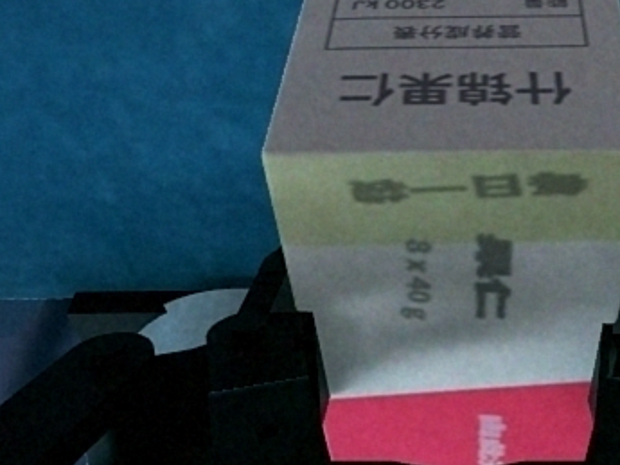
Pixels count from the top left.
pixel [610, 209] compared to pixel [101, 309], nearer: pixel [610, 209]
Distance (pixel [310, 133], pixel [563, 464]): 0.052 m
pixel [396, 97] depth estimate: 0.114 m
range to pixel [563, 464]: 0.096 m
depth of pixel [310, 133]: 0.111 m
